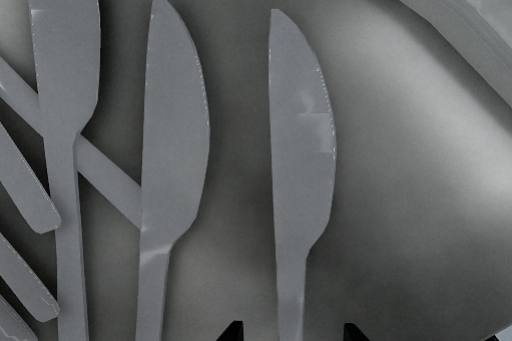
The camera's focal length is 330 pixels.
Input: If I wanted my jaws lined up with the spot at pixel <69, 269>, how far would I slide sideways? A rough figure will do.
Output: Left: 3 inches
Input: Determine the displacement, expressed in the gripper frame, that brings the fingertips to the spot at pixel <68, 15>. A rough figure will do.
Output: Left: 2 inches, up: 4 inches and forward: 0 inches
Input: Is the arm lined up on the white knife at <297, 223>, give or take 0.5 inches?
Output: No
